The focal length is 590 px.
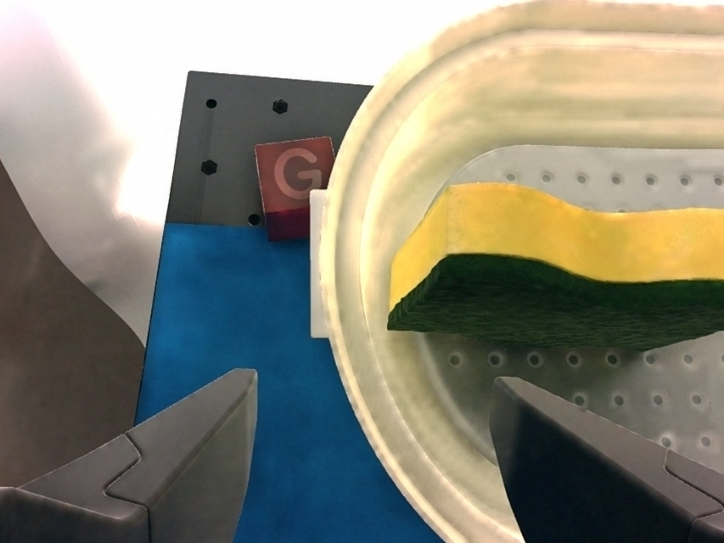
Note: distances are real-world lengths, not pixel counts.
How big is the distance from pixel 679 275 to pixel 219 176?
0.176m

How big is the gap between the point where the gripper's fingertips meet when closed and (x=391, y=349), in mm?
119

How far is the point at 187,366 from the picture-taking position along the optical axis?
0.223 metres

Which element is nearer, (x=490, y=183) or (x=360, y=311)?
(x=490, y=183)

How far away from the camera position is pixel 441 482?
178mm

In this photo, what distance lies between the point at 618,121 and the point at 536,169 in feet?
0.154

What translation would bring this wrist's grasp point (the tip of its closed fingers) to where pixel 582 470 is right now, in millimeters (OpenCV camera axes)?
(26, 2, -32)

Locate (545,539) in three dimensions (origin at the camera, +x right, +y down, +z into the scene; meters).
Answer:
(0.027, 0.039, 0.087)

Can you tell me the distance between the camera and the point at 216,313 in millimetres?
231

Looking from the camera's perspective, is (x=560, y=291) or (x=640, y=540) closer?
(x=640, y=540)

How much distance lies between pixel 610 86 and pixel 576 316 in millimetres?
123

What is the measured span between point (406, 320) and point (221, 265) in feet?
0.268

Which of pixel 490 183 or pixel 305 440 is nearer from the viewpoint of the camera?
pixel 490 183

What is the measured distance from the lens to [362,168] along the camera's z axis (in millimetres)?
211

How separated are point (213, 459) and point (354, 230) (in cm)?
13.3

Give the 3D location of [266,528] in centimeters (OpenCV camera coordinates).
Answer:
(-3.4, 9.1, 20.8)

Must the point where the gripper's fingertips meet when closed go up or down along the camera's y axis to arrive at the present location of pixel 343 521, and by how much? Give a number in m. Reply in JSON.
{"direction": "down", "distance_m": 0.065}

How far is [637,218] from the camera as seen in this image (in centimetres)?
18.3

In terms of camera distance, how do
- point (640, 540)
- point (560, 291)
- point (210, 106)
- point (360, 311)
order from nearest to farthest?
point (640, 540) → point (560, 291) → point (360, 311) → point (210, 106)

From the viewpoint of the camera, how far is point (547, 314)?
187 mm

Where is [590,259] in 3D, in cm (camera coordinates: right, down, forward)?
(6.7, -0.4, 17.7)

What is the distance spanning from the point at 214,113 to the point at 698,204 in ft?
0.710

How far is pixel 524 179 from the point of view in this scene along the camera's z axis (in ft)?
0.848

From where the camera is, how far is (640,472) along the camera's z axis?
0.070 metres

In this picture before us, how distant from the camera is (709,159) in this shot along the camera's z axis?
272 millimetres

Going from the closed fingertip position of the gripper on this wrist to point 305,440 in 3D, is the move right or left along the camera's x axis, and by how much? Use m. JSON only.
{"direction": "left", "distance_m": 0.023}

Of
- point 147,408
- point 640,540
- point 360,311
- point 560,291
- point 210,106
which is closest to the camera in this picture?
point 640,540
